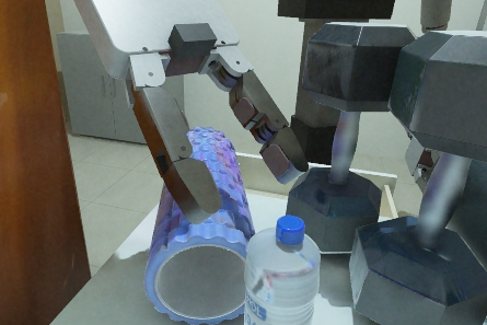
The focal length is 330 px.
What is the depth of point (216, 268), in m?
0.45
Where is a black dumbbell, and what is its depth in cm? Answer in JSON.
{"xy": [397, 289], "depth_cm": 35.1}
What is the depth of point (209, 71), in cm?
38.6
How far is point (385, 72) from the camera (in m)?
0.38
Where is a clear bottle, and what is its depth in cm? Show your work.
Pixel: (266, 277)
Edge pixels: (246, 290), (317, 292)
Apparent size = √((317 − 246)² + (292 − 290)²) = 71 px
Physical size ≈ 6.2 cm
Distance = focal length × physical size / apparent size = 330 × 6.2 / 71 = 28.8 cm
